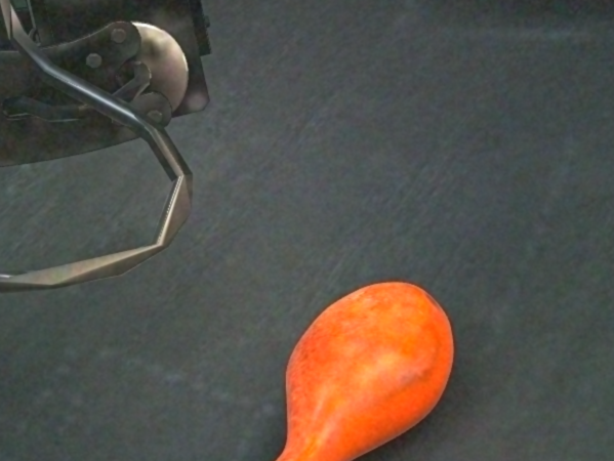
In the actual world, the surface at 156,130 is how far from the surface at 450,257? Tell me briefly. 183 mm or so.
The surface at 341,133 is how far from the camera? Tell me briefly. About 726 mm from the camera.
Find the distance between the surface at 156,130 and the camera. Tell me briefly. Depth: 480 mm.
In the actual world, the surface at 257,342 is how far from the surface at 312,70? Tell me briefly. Close to 149 mm.
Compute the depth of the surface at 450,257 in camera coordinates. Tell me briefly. Maybe 645 mm.
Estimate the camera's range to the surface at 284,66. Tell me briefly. Roughly 779 mm from the viewpoint.
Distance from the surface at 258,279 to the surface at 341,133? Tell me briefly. Around 73 mm, point to point.
